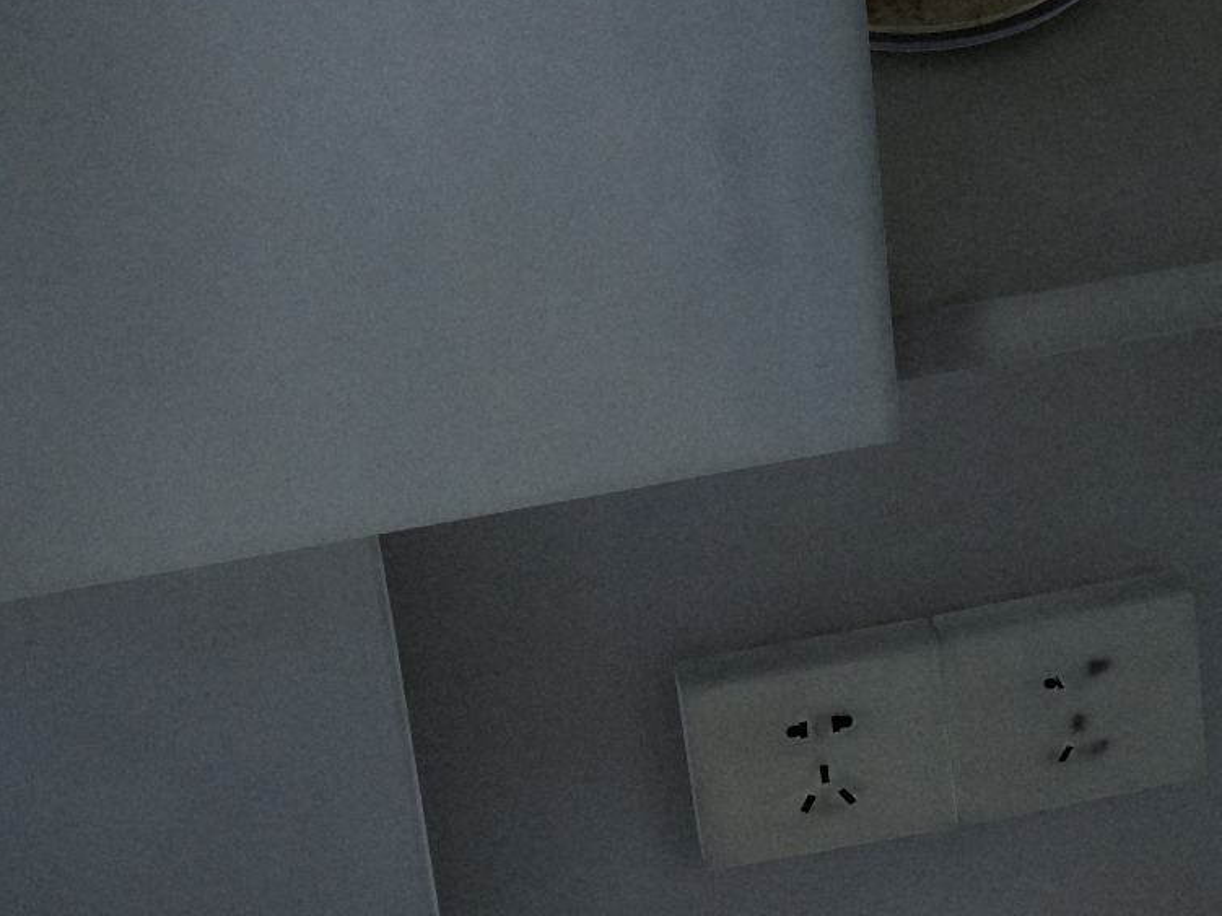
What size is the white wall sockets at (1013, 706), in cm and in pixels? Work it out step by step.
Actual size ~ 17.0 cm
Edges: (688, 768), (1198, 672)
Size in the image = sqrt((1198 - 688)**2 + (768 - 672)**2) = 519 px
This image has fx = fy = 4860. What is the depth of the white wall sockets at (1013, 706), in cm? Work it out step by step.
Depth = focal length * actual size / size in the image = 4860 * 17.0 / 519 = 159.2 cm
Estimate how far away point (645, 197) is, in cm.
95.3
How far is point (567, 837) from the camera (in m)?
1.62
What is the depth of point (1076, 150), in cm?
104.0
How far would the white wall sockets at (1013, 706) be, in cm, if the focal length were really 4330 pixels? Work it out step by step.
Depth = focal length * actual size / size in the image = 4330 * 17.0 / 519 = 141.8 cm
